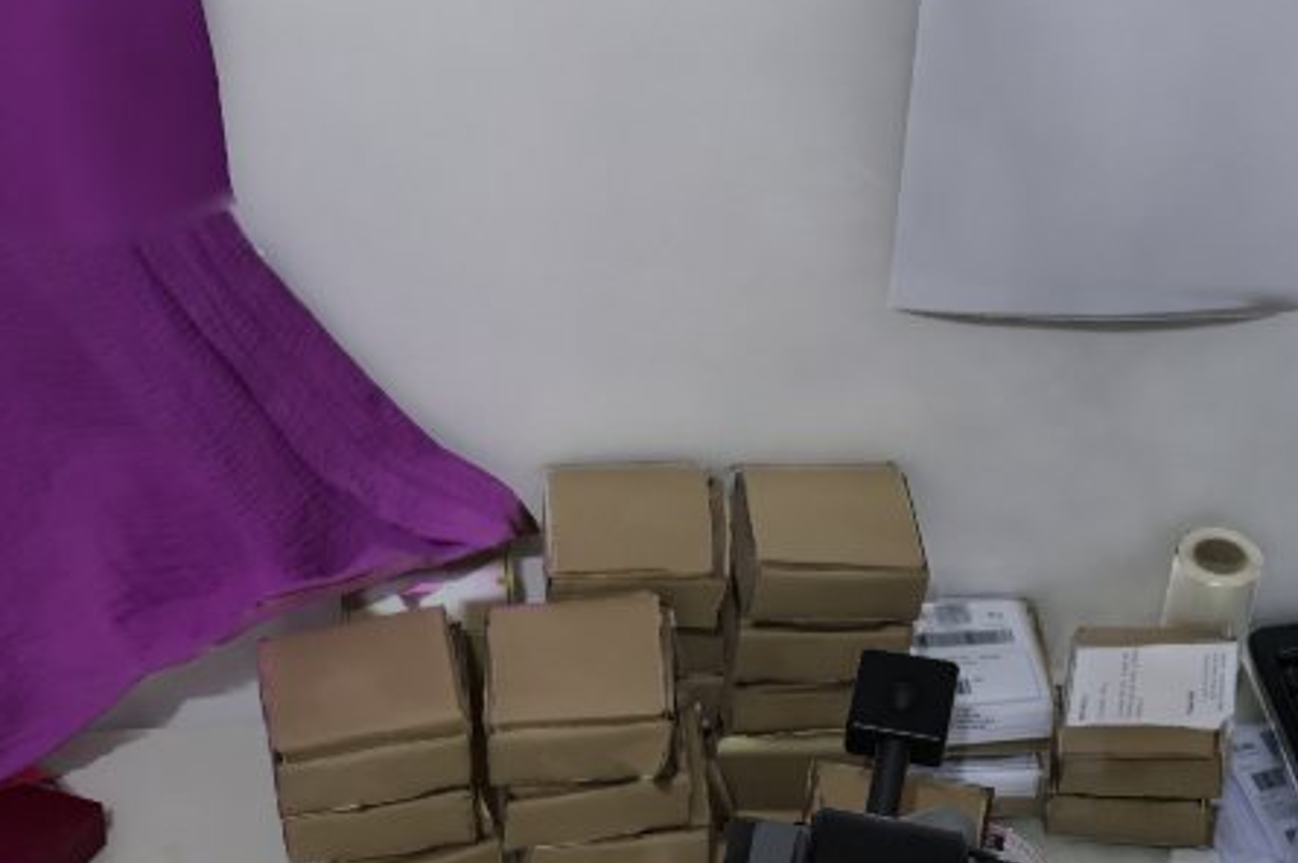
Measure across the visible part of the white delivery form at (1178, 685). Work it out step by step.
Real size ≈ 7.8 cm
Opposite edges: (1073, 685), (1236, 685)
Size in the image = 1236 - 1073 = 163 px
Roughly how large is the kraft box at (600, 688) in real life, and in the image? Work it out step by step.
Real size ≈ 7.9 cm
Opposite edges: (484, 694), (673, 685)
Size in the image = sqrt((673 - 484)^2 + (694 - 685)^2) = 189 px
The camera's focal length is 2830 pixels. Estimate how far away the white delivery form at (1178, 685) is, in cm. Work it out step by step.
Distance = focal length * real size / size in the image = 2830 * 7.8 / 163 = 135.4 cm
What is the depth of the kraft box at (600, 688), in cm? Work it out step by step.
Distance = focal length * real size / size in the image = 2830 * 7.9 / 189 = 118.3 cm
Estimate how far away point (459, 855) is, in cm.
121.4
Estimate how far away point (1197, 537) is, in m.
1.402
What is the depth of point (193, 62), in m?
1.116
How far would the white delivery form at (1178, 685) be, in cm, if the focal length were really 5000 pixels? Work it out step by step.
Distance = focal length * real size / size in the image = 5000 * 7.8 / 163 = 239.3 cm
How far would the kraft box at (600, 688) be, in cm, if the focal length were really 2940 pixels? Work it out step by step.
Distance = focal length * real size / size in the image = 2940 * 7.9 / 189 = 122.9 cm
